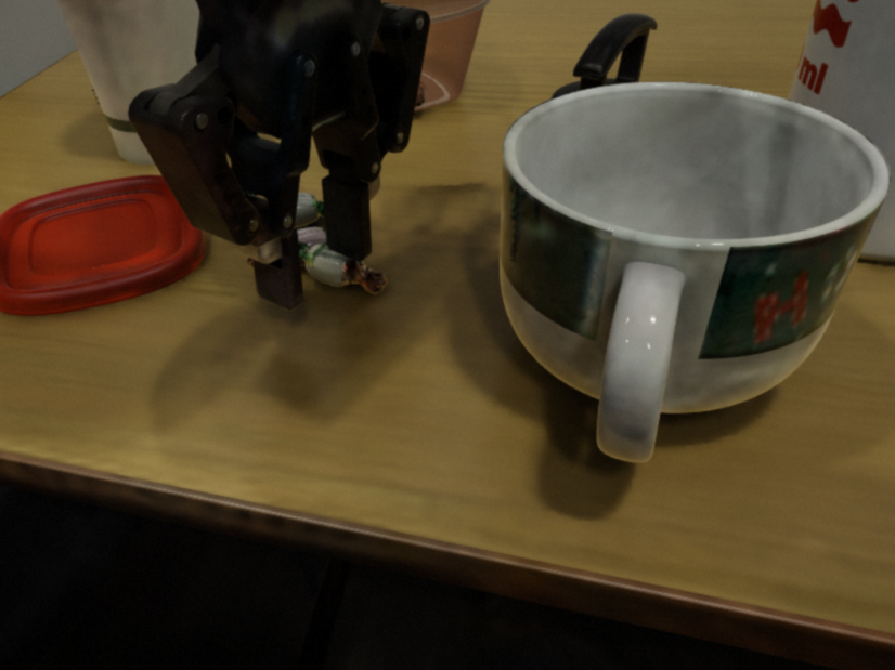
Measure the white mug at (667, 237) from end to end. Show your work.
True size ~ 13.2 cm
Endpoints: (513, 328), (856, 128)
Apparent size = sqrt((856 - 513)**2 + (328 - 128)**2) = 397 px
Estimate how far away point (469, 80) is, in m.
0.556
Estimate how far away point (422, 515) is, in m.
0.258
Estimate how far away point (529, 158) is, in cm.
29.9
